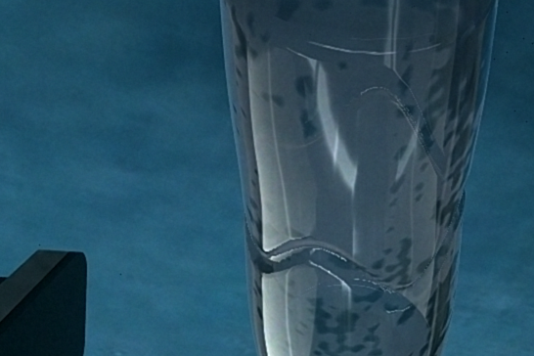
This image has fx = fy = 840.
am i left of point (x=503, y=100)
Yes.
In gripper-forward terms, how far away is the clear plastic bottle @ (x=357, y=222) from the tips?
16 millimetres.
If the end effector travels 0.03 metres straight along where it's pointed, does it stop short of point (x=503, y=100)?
Yes.
